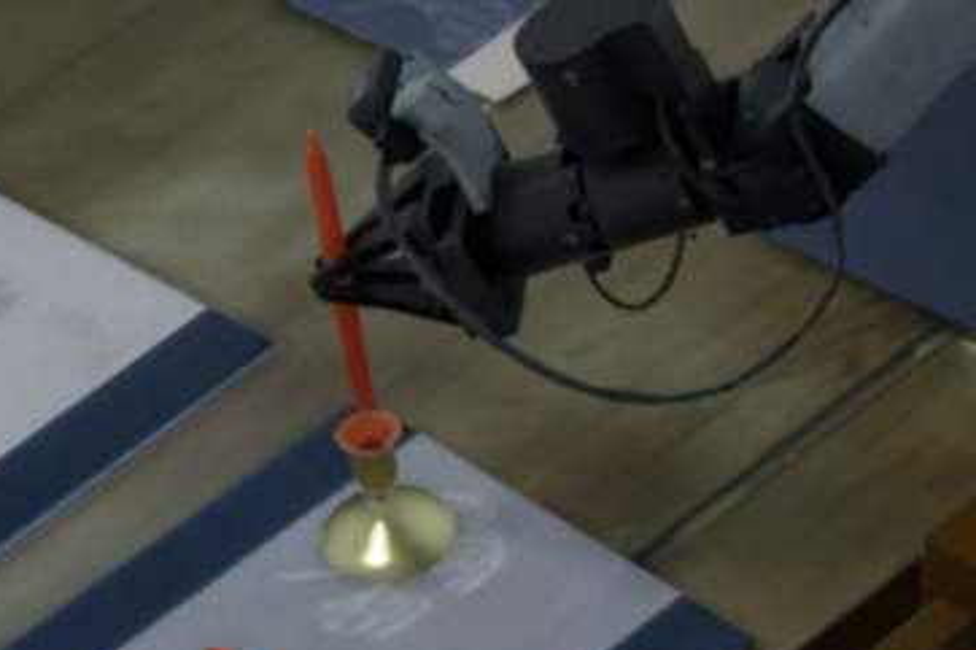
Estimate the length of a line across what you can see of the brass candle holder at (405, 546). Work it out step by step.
True span ~ 8.6 cm
Edge pixels: (388, 413), (388, 579)
Span in pixels = 579 - 413 = 166 px
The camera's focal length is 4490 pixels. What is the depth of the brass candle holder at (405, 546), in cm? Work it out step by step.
Distance = focal length * true span / span in pixels = 4490 * 8.6 / 166 = 232.6 cm
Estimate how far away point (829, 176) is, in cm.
209.9
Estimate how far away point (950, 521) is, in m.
2.00
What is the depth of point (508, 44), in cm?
265.5
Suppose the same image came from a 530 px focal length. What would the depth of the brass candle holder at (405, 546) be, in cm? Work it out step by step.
Distance = focal length * true span / span in pixels = 530 * 8.6 / 166 = 27.5 cm
